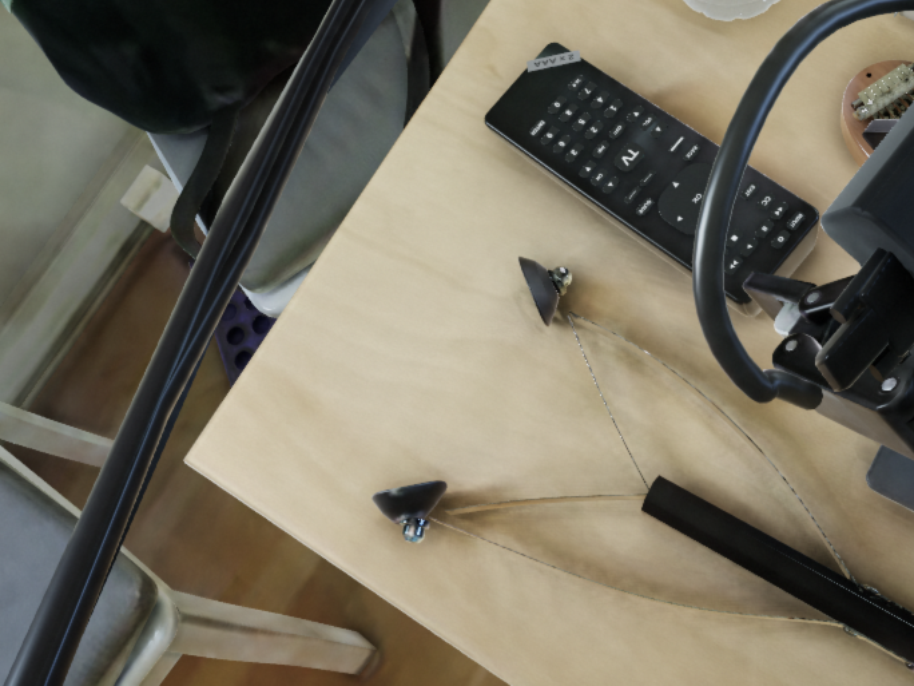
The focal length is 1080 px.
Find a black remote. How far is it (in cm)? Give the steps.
Position in the image: (593, 154)
Edge pixels: (584, 202), (653, 104)
Span in the image = sqrt((653 - 584)**2 + (202 - 104)**2) = 120 px
True span ~ 5.6 cm
Distance from the camera = focal length * true span / span in the image = 1080 * 5.6 / 120 = 50.4 cm
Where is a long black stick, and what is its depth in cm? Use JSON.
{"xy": [823, 593], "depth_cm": 41.6}
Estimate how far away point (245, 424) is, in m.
0.524
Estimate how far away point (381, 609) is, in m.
1.225
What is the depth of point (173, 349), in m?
0.111
